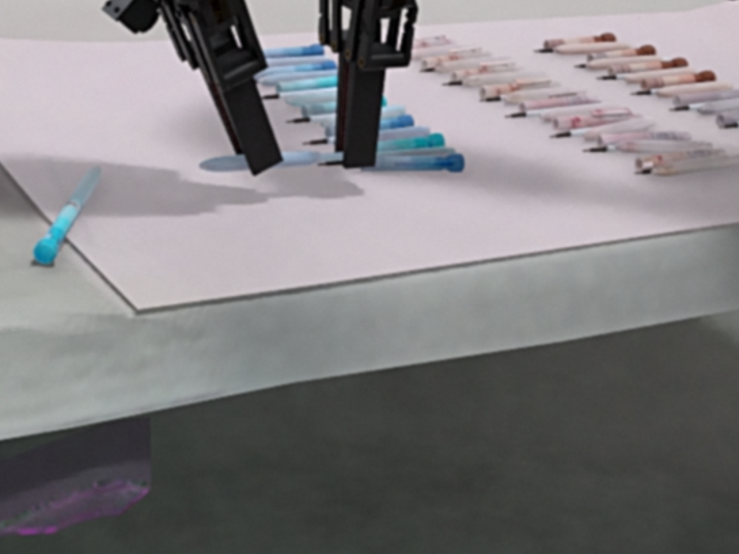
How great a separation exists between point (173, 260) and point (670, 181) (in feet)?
1.330

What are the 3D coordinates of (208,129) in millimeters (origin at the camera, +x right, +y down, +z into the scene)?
(-121, -111, 1123)

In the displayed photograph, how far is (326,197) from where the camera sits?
101.0 cm

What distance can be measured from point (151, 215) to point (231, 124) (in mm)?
77

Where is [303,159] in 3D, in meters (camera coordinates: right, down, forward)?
(-0.044, -0.078, 0.993)

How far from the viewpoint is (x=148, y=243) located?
90.8 cm

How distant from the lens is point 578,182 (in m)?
1.085

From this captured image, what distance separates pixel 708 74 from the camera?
4.437 ft

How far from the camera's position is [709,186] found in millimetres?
1103

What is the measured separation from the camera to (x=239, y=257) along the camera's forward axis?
2.956 ft

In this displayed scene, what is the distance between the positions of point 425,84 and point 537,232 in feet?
1.113

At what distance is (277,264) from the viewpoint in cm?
89.7

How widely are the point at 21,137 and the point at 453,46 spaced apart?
46.6 cm

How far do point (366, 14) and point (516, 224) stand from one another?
6.79 inches

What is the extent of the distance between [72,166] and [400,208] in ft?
0.746

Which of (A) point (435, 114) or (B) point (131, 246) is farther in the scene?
(A) point (435, 114)

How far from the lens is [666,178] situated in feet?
3.646

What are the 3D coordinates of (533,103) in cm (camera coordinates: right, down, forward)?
(13.3, -14.2, 123.1)

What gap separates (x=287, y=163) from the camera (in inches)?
38.91
